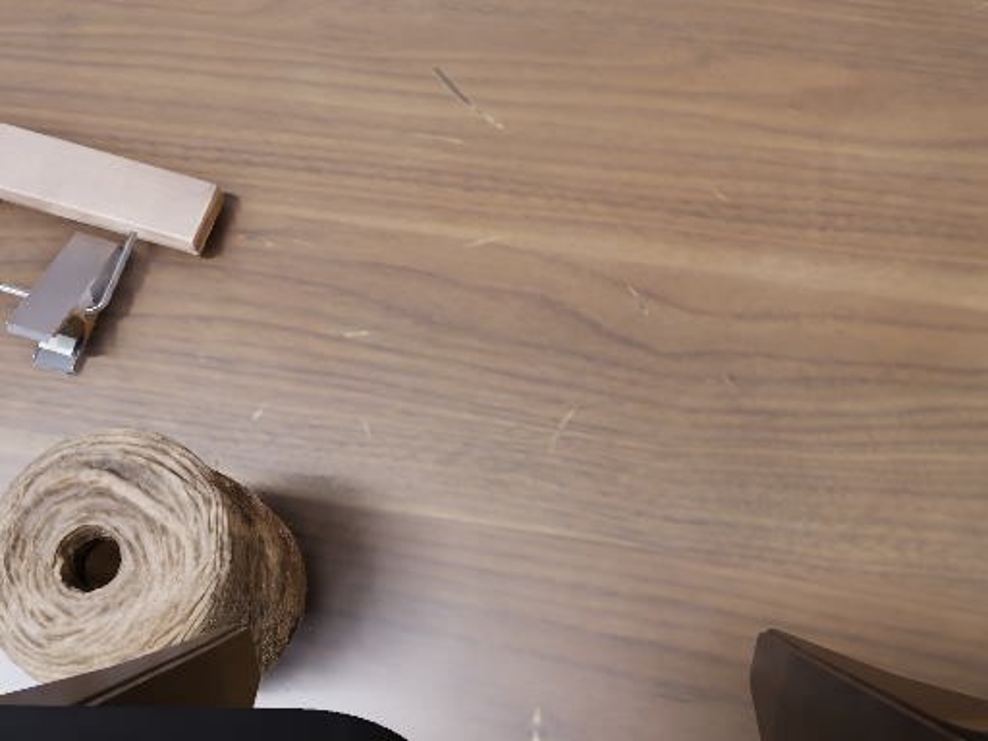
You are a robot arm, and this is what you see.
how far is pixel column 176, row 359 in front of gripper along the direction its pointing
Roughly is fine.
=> Something like 22 centimeters.
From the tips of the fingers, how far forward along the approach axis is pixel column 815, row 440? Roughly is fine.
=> It's 20 centimeters.
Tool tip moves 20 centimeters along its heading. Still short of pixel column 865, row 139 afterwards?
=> Yep
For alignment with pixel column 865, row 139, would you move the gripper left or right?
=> Right, that's it.
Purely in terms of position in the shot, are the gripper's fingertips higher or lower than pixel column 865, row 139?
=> The gripper's fingertips are lower in the shot.
